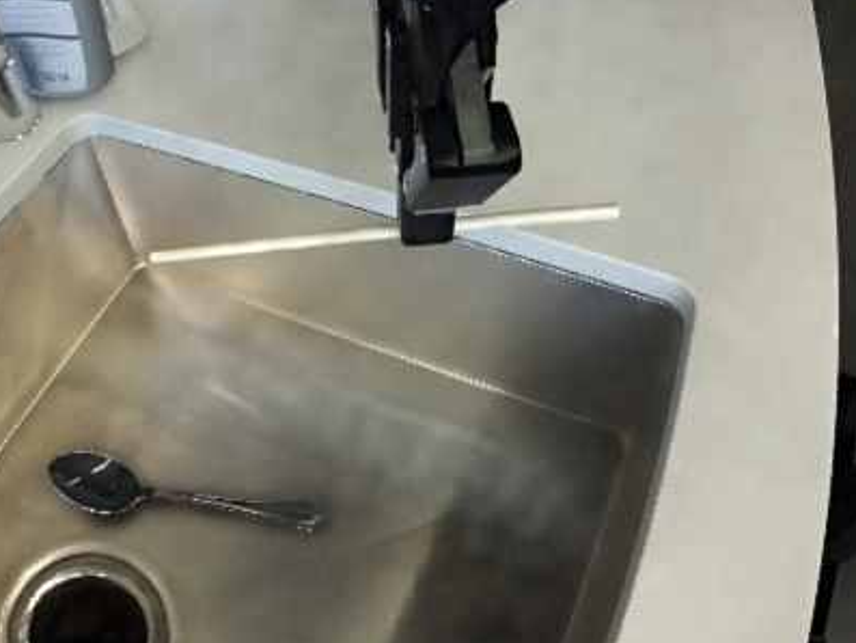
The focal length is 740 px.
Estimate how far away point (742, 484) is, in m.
0.286
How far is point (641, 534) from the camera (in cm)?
28.9
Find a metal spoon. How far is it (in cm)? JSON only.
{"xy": [87, 482], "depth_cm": 48.1}
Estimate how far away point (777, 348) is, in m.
0.330
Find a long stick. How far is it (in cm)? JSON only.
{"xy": [259, 244], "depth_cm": 30.4}
